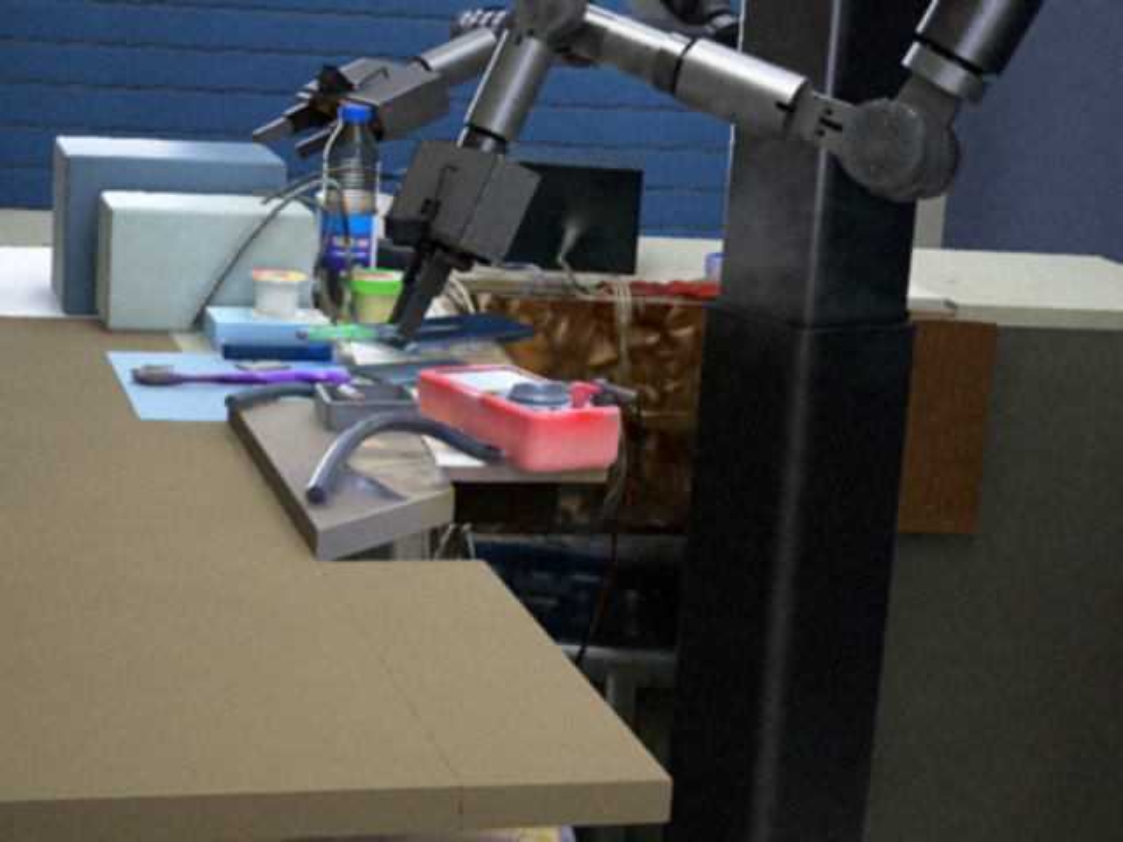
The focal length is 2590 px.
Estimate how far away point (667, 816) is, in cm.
130.6
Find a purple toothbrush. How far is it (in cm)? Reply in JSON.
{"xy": [221, 378], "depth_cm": 212.9}
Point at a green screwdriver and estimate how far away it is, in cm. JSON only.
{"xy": [367, 332], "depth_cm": 220.3}
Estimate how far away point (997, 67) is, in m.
2.163
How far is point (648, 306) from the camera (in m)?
2.947
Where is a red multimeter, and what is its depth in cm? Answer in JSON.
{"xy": [579, 432], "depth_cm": 191.8}
